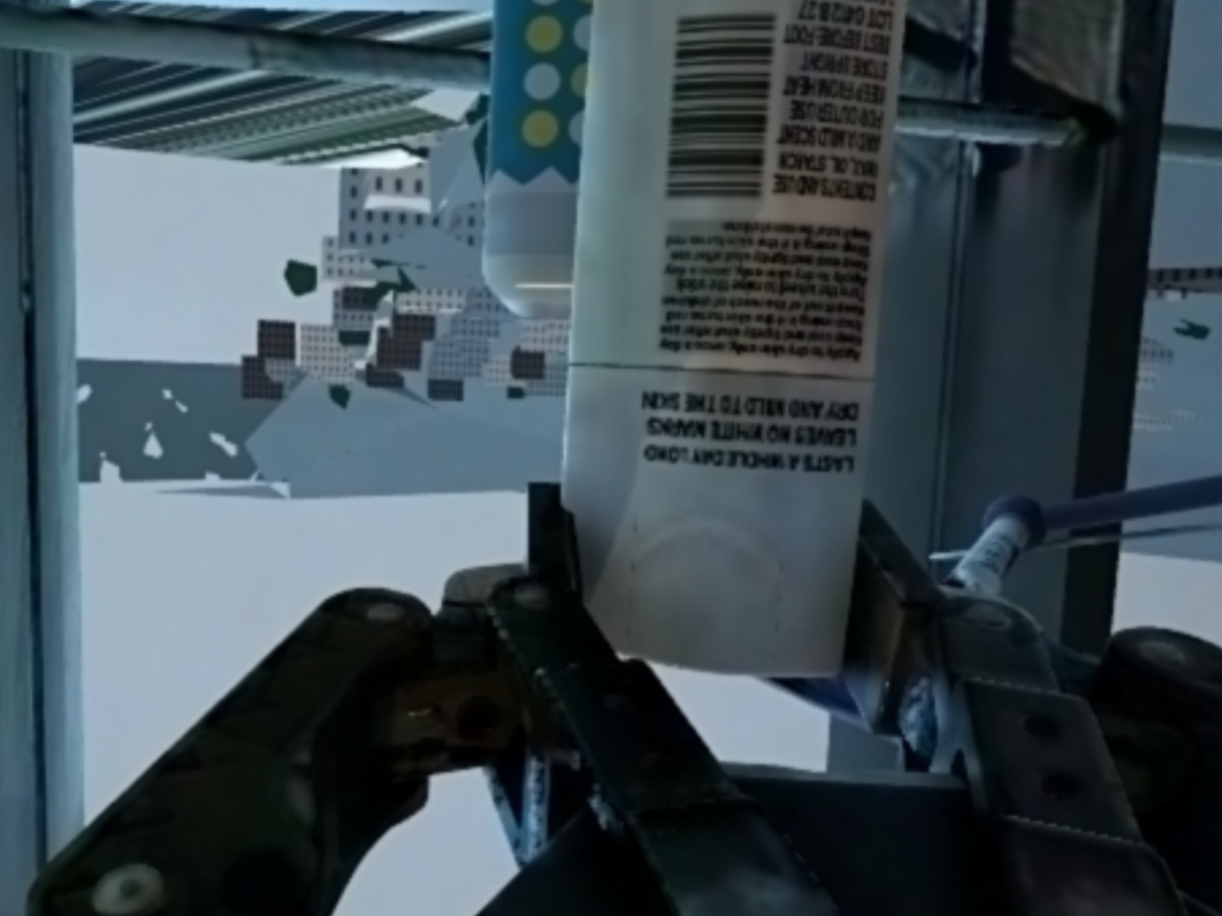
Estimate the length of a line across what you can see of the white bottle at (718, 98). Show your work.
Actual span ≈ 4.4 cm
Endpoints: (585, 88), (896, 113)
Apparent span = √((896 − 585)² + (113 − 88)²) = 312 px
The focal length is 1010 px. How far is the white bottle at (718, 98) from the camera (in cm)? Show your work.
Distance = focal length × actual span / apparent span = 1010 × 4.4 / 312 = 14.2 cm
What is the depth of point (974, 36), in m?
1.071
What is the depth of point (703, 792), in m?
0.086
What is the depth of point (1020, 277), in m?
1.013
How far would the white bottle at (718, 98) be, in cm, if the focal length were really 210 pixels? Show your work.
Distance = focal length × actual span / apparent span = 210 × 4.4 / 312 = 3.0 cm
